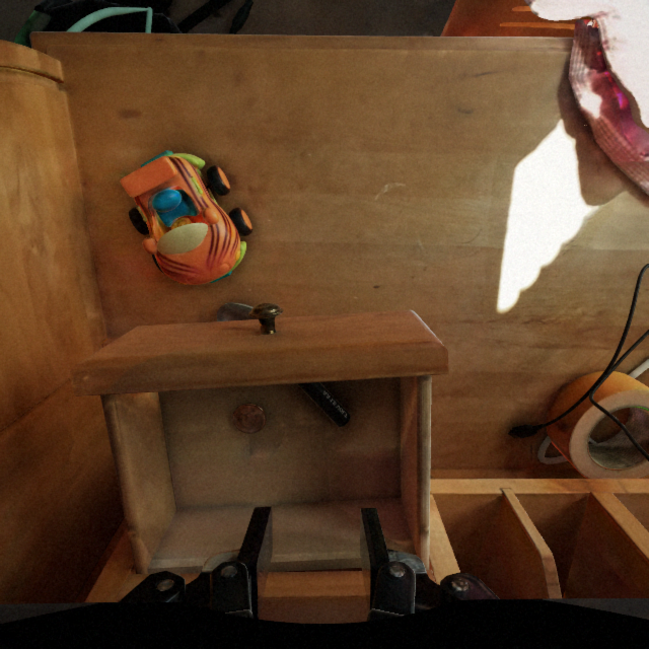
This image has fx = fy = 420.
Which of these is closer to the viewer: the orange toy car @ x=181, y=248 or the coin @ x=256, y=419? The coin, it seems.
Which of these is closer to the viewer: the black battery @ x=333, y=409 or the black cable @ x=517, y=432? The black battery, it seems.
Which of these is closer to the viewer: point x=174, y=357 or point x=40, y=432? Point x=174, y=357, it seems.
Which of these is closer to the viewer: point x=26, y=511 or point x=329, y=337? Point x=329, y=337, it seems.
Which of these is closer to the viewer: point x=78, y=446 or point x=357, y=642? Point x=357, y=642, it seems.
